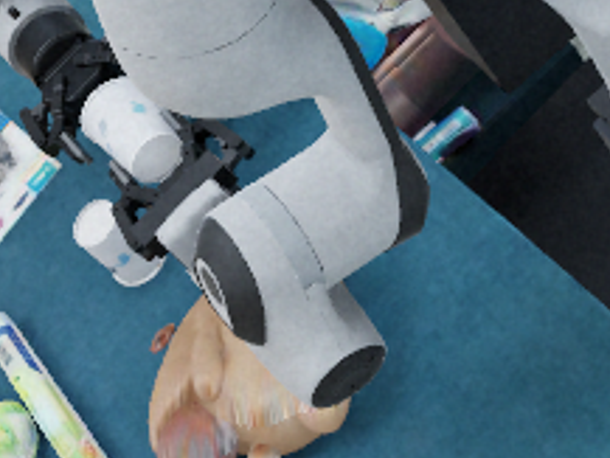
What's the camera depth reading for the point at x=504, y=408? Approximately 1.17 m.
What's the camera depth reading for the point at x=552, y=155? Approximately 1.91 m.
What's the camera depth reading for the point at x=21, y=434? Approximately 1.38 m.
